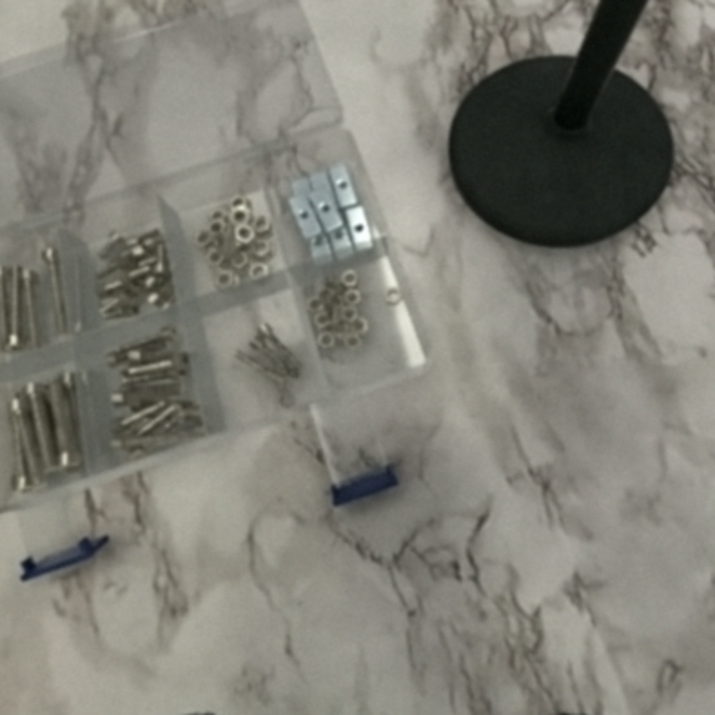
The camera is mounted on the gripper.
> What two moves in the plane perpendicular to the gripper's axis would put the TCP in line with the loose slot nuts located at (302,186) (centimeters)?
Left by 4.4 centimeters, up by 14.6 centimeters.
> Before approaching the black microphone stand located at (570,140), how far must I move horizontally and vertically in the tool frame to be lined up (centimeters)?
Right by 8.5 centimeters, up by 16.1 centimeters.
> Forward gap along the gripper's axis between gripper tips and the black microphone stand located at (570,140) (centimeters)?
11.8 centimeters.
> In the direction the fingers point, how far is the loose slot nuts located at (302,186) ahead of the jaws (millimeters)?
136 millimeters.
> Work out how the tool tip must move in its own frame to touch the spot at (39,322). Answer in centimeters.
Left by 17.2 centimeters, up by 7.7 centimeters, forward by 12.1 centimeters.
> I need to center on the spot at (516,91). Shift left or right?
Right.
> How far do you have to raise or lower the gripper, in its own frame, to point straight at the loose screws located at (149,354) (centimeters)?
Up by 6.2 centimeters.
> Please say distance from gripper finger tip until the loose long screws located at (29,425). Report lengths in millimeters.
187 millimeters.
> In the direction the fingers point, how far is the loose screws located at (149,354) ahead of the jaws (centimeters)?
10.4 centimeters.
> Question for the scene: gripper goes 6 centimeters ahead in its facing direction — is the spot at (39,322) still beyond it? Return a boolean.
True
